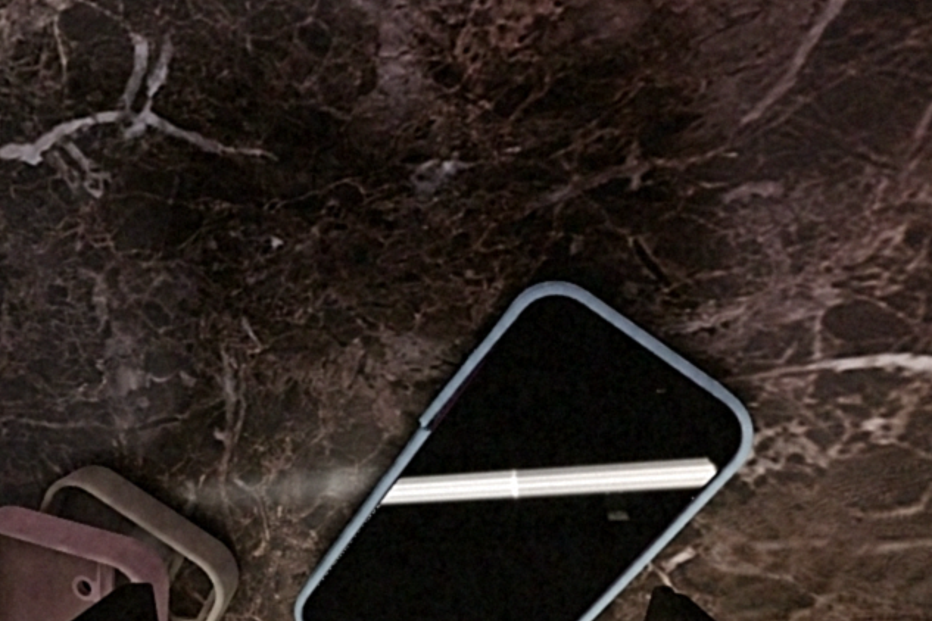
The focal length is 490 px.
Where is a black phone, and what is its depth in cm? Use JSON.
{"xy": [539, 465], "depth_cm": 14.4}
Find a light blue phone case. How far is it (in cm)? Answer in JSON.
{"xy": [729, 398], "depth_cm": 13.1}
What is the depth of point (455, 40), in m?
0.140
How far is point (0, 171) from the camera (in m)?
0.170
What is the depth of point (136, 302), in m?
0.170
